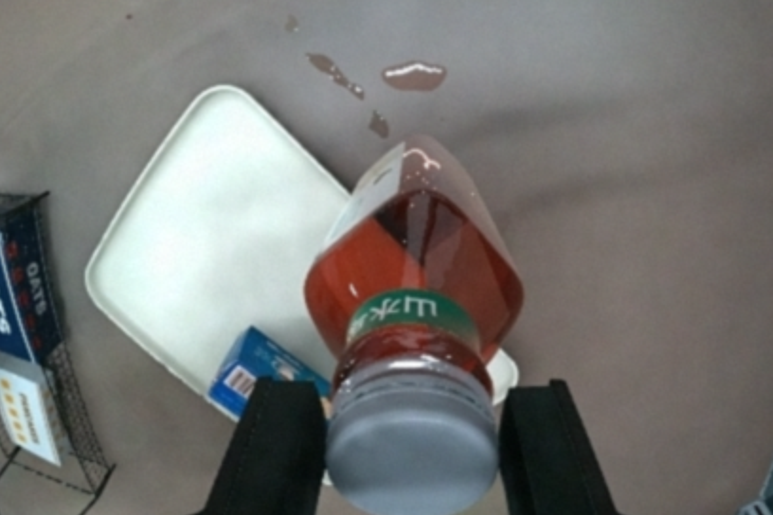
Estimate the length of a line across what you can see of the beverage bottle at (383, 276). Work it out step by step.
Actual span ≈ 7.4 cm
Edge pixels: (307, 278), (518, 275)
Span in pixels = √((518 - 307)² + (278 - 275)²) = 211 px
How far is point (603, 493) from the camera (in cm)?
7.5
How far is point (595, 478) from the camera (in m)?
0.078
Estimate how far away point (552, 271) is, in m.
0.373
